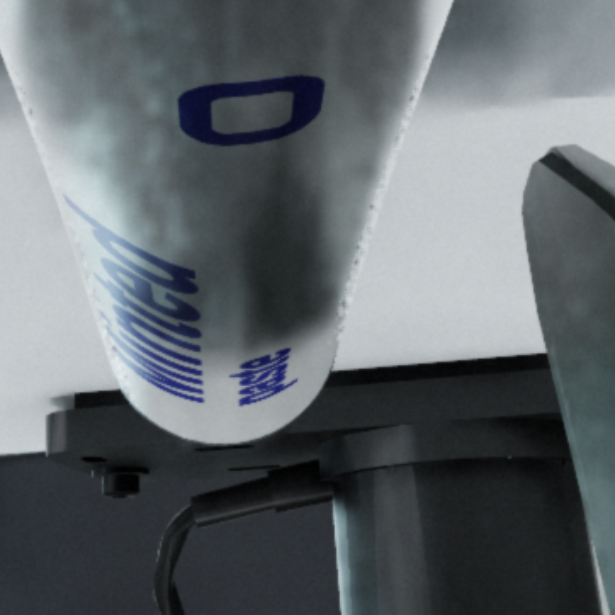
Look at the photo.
Prompt: The spot at pixel (361, 542), relative to the gripper: left side or right side? Return JSON.
Response: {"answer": "right"}

Prompt: Suppose you drive the end effector forward by 5 cm. Would you still come up short of the spot at pixel (490, 422)? Return JSON.
Response: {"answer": false}

Prompt: Would the gripper have to move left or right to meet the spot at pixel (359, 478)? Return JSON.
Response: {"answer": "right"}

Prompt: How far should the end effector advance along its axis to be level with the spot at pixel (359, 478) (cm)? Return JSON.
Response: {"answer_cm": 2.6}

Prompt: Where is the spot at pixel (490, 422) left-right relative to the gripper fingers, and how far (cm)? Return JSON. Positive means left.
Response: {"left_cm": -6.7}

